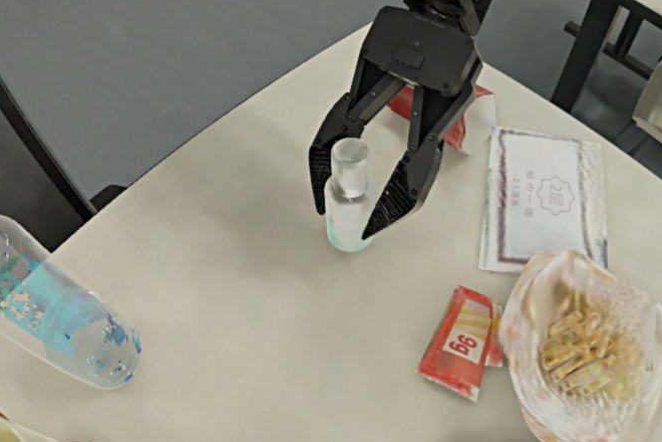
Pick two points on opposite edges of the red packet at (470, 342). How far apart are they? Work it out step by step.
True span ≈ 5.8 cm
Edge pixels: (437, 327), (502, 358)
Span in the image = √((502 − 437)² + (358 − 327)²) = 72 px
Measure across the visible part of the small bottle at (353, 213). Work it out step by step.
True span ≈ 3.6 cm
Edge pixels: (326, 214), (371, 213)
Span in the image = √((371 − 326)² + (214 − 213)²) = 45 px
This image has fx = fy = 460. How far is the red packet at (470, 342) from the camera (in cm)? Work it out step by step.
Depth = focal length × true span / span in the image = 460 × 5.8 / 72 = 37.1 cm
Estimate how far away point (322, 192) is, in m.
0.364
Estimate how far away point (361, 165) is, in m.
0.308
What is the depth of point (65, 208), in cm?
61.4
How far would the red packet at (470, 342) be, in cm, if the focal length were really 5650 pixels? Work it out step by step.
Depth = focal length × true span / span in the image = 5650 × 5.8 / 72 = 455.1 cm
